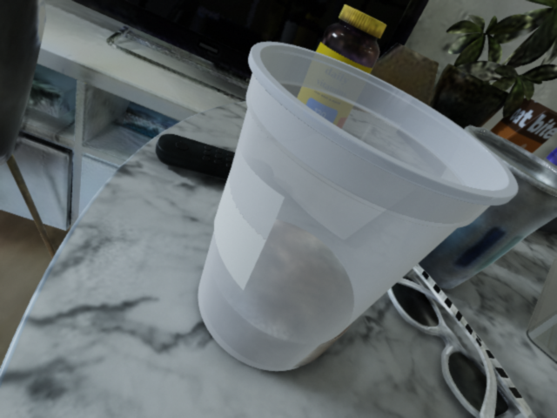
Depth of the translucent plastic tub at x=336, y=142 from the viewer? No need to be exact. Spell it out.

Nine centimetres

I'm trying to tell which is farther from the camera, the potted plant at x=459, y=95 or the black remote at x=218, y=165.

The potted plant

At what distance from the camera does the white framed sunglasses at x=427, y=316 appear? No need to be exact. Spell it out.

Twenty-six centimetres

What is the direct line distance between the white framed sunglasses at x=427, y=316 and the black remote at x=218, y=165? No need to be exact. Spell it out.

Twenty-one centimetres

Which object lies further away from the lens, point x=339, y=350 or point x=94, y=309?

Point x=339, y=350

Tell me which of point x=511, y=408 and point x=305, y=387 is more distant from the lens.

Point x=511, y=408

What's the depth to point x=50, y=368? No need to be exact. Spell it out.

Fourteen centimetres

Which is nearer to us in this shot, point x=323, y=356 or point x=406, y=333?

Point x=323, y=356

